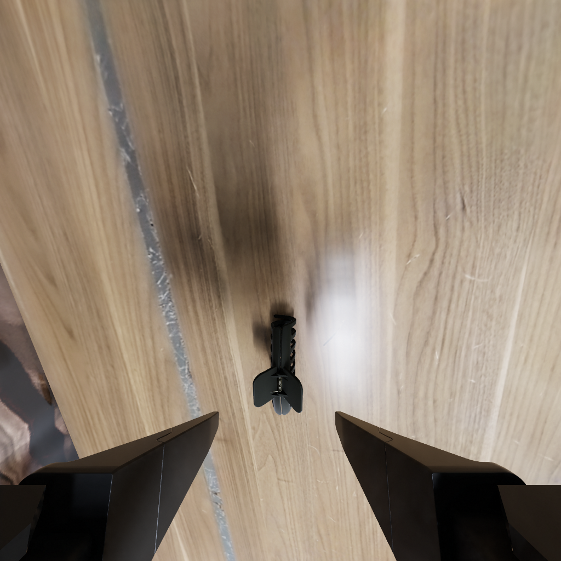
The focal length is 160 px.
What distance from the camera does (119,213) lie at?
190 millimetres

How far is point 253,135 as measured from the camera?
0.504 ft

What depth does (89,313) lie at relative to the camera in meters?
0.226

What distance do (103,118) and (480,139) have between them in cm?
35.4

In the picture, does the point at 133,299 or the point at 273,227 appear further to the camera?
the point at 133,299

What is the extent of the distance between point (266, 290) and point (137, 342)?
0.201 metres

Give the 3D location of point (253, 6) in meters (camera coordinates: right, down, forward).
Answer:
(-0.023, -0.228, 0.135)

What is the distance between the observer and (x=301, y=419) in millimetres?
210

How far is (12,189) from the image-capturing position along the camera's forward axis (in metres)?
0.204

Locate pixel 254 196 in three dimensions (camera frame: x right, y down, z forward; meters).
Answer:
(-0.026, -0.085, 0.164)

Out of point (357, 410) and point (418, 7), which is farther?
point (357, 410)

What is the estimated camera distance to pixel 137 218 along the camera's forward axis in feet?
0.616

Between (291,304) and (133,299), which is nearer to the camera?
(291,304)

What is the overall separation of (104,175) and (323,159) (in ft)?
0.787

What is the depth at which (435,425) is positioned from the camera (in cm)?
18.4

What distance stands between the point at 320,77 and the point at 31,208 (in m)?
0.365

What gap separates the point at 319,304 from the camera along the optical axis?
6.95 inches

